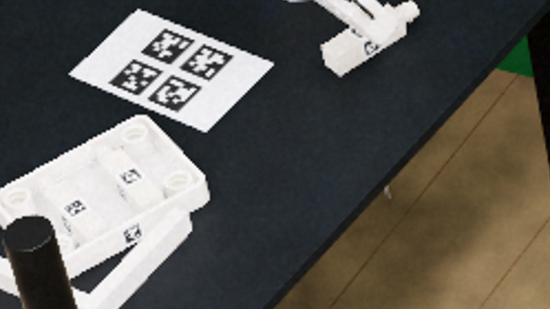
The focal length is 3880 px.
1. From the spot at (146,219), how far is the white sheet seen at (162,84)?
About 0.8 feet apart.
2. Is the white sheet seen at (162,84) farther from the camera than the spot at (447,190)? (Y/N)
N
3. If I'm looking through this camera, how far away is the spot at (175,122)?
Its depth is about 14.7 feet.
4. Camera-to-spot at (515,272) range?
Looks like 17.3 feet.
5. Which one's nearer, the spot at (210,265) or the spot at (482,226)?
The nearer one is the spot at (210,265).
6. Find the distance between the spot at (146,219) and the camera.
Close to 14.3 feet.
7. Camera distance of the spot at (548,96)?
It's roughly 15.6 feet from the lens.
